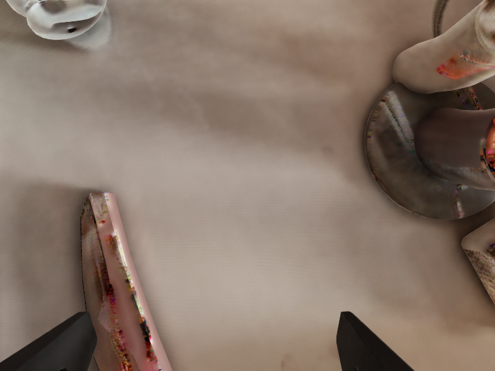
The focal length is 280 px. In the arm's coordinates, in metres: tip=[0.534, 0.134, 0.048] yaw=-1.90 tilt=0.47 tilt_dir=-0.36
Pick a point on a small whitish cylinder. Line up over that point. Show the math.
Small whitish cylinder: pixel (463, 44)
Where the gripper would land: (226, 274)
Offset right in the picture: about 0.099 m
Offset up in the picture: about 0.106 m
Picture right, in the arm's axes = (cos(yaw), sin(yaw)) = (cos(-1.90), sin(-1.90)) = (-0.323, -0.946)
Picture up, in the arm's axes = (-sin(yaw), cos(yaw)) = (0.946, -0.323)
Move = offset right * picture right + offset up * picture up = 0.099 * (-0.323, -0.946) + 0.106 * (0.946, -0.323) = (0.068, -0.128) m
Target = tip + move = (0.534, 0.134) + (0.068, -0.128) = (0.602, 0.006) m
Distance to move = sqrt(0.068^2 + (-0.128)^2) = 0.145 m
Already lined up (within 0.02 m)? 0.145 >= 0.02, so no
